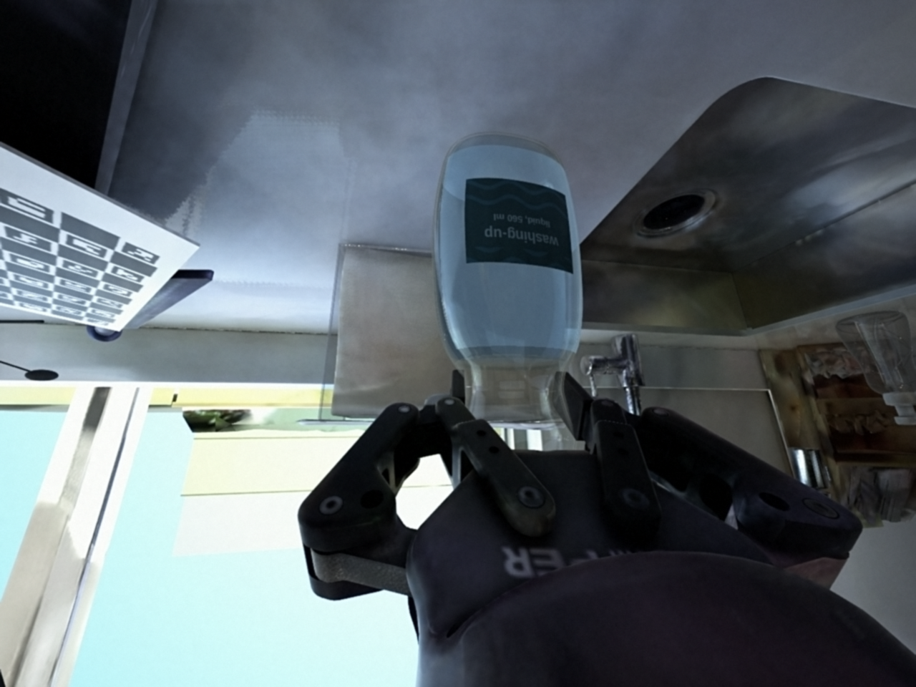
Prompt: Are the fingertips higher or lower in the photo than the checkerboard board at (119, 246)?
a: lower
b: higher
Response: a

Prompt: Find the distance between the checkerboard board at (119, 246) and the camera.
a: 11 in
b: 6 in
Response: b

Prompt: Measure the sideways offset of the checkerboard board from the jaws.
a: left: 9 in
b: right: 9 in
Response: a

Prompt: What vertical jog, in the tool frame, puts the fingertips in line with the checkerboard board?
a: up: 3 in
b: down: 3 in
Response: a

